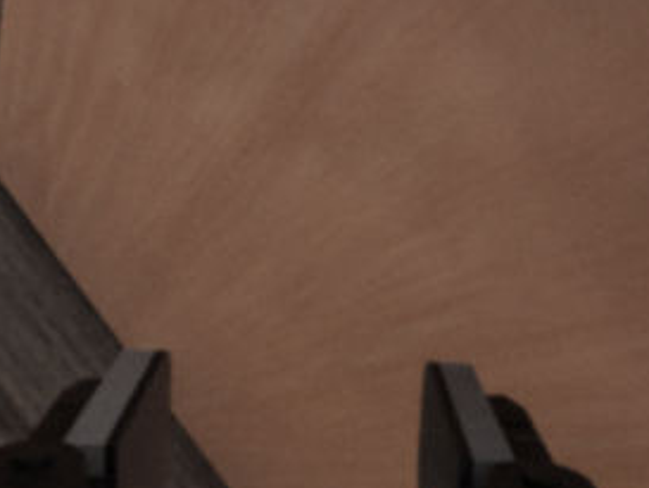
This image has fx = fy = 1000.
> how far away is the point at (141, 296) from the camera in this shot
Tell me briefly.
The point at (141, 296) sits about 71.6 centimeters away.
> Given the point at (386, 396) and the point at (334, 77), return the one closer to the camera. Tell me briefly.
It's the point at (334, 77).
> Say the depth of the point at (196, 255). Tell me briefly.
Looks like 56.4 centimeters.
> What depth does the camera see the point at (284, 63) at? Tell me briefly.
Approximately 35.5 centimeters.
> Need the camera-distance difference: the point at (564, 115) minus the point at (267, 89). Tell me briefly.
Approximately -11.9 centimeters.
